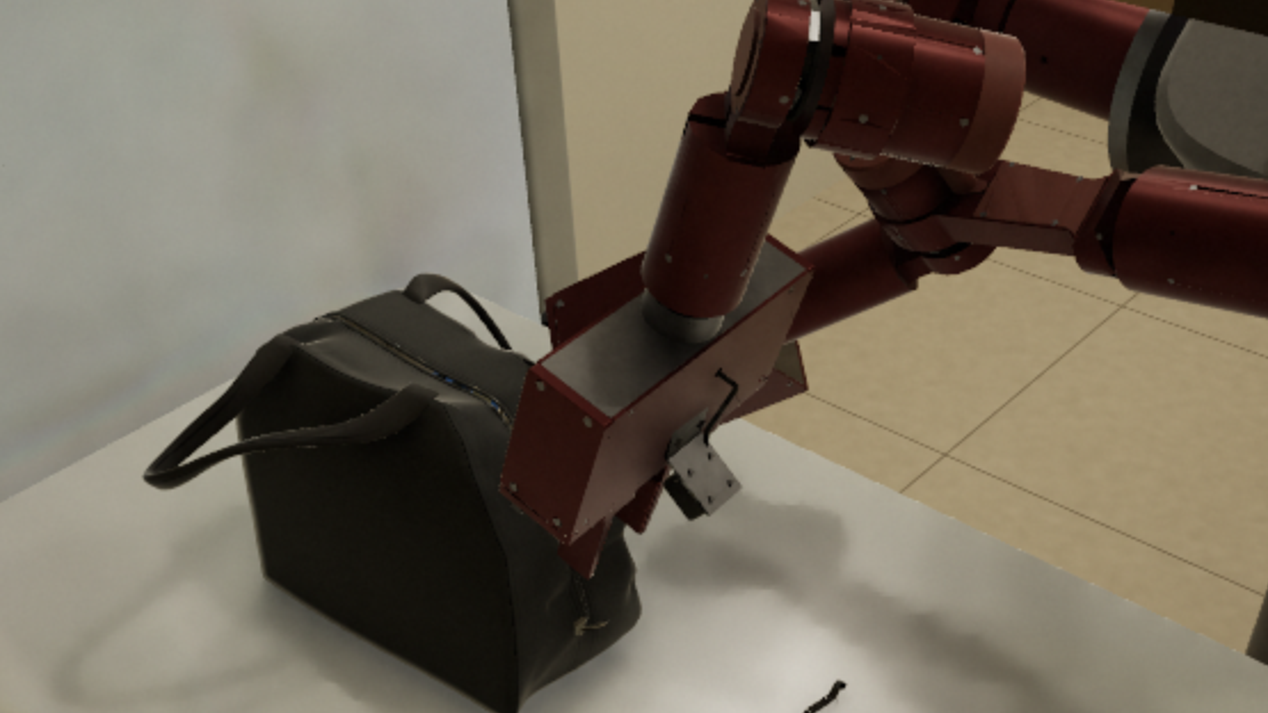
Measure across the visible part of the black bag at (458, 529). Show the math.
Real size ≈ 26.3 cm
Edges: (262, 345), (595, 658)
Size in pixels = sqrt((595 - 262)^2 + (658 - 345)^2) = 457 px
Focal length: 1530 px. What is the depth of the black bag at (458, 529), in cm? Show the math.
Depth = focal length * real size / size in pixels = 1530 * 26.3 / 457 = 88.1 cm
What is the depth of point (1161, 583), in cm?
226.0
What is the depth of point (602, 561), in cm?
87.4
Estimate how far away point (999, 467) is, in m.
2.501
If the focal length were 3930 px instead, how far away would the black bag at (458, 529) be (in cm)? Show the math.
Depth = focal length * real size / size in pixels = 3930 * 26.3 / 457 = 226.2 cm
